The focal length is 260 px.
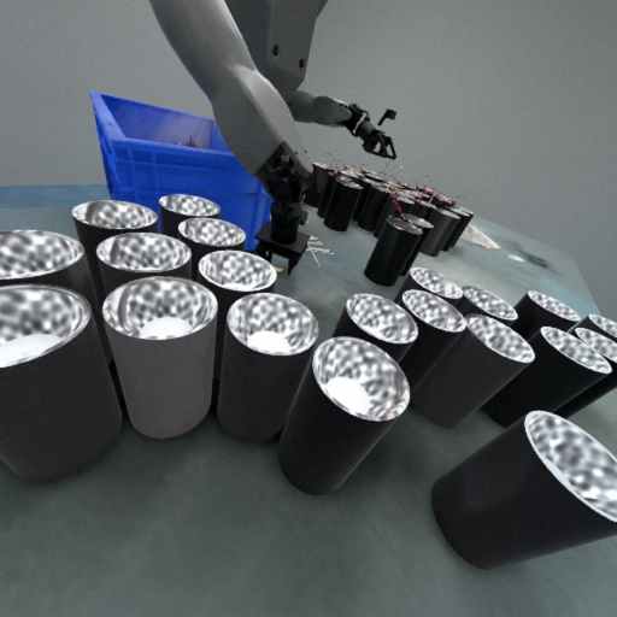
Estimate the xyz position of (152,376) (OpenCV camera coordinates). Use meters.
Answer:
(-0.134, 0.059, 0.228)

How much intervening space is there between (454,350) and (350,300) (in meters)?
0.166

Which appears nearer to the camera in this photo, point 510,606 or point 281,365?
point 281,365

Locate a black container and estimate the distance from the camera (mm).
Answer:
(387,250), 670 mm

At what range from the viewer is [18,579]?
7.72 inches

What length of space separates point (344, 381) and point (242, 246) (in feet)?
0.764

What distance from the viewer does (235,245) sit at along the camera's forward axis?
1.168 feet

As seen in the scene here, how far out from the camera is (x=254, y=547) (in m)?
0.243

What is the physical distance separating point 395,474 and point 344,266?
53.6 cm

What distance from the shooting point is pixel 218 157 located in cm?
48.5

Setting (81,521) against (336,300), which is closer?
(81,521)

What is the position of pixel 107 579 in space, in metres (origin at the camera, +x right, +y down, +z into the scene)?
(-0.157, 0.211, 0.207)

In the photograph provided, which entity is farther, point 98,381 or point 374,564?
point 374,564

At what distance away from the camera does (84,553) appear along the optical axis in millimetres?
214

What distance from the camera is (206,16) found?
375 mm

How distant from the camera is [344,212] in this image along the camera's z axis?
934 mm

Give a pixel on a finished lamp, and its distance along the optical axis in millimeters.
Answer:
[159, 348], 210 millimeters

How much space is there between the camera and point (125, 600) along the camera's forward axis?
201 mm

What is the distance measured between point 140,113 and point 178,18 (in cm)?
39.6
